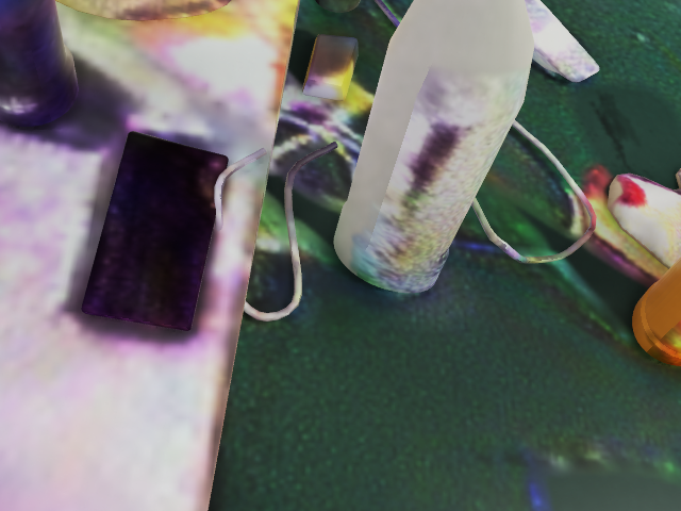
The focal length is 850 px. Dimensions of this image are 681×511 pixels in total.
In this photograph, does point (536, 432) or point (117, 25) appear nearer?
point (536, 432)

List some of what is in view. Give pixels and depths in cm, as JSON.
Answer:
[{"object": "whitish bottle", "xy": [442, 85], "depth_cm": 43.8}, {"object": "black phone", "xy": [144, 216], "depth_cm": 58.2}, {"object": "small rounded block", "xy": [338, 61], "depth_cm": 70.9}]

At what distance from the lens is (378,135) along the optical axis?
50.2cm

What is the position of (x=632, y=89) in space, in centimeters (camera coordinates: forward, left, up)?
(77.5, -26.6, 15.1)

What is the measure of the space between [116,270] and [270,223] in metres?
0.135

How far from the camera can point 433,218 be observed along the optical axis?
53.9 cm

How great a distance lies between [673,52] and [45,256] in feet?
1.960

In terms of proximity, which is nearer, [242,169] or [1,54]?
[1,54]

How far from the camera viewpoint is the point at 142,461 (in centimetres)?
50.8

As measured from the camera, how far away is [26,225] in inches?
22.53

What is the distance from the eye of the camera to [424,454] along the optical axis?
1.898ft

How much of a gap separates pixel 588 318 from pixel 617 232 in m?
0.088

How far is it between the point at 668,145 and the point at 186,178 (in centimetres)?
42.6

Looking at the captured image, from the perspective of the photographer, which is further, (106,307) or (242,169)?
(242,169)

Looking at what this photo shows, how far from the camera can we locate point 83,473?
19.68 inches

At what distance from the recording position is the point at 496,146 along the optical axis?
479mm

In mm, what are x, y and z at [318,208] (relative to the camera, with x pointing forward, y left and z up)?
(662, 17, 37)

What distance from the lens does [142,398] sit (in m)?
0.527
